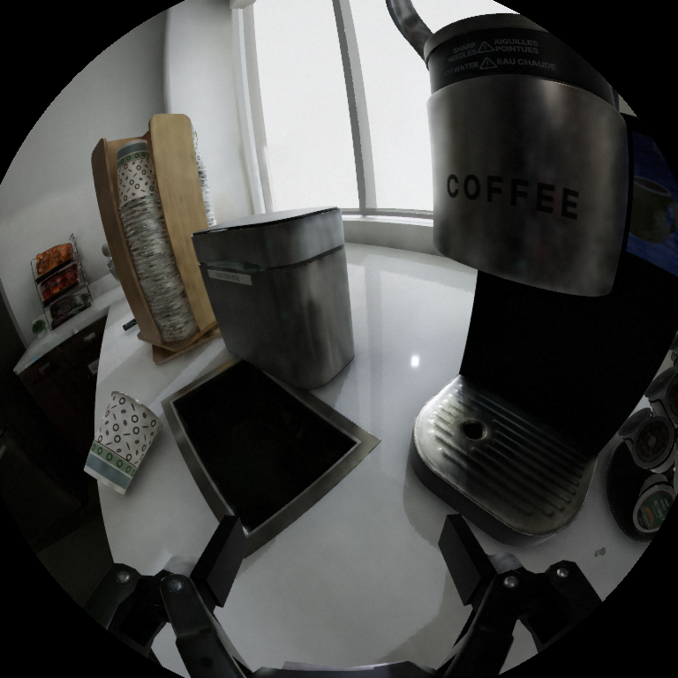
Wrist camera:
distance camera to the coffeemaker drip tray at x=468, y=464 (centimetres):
18
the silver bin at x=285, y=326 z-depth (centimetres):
29
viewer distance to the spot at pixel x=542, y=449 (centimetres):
17
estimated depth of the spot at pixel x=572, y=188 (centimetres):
6
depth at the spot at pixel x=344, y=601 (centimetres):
13
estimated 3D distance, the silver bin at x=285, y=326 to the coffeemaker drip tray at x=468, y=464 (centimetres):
24
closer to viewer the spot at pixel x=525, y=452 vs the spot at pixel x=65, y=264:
spot at pixel x=525, y=452
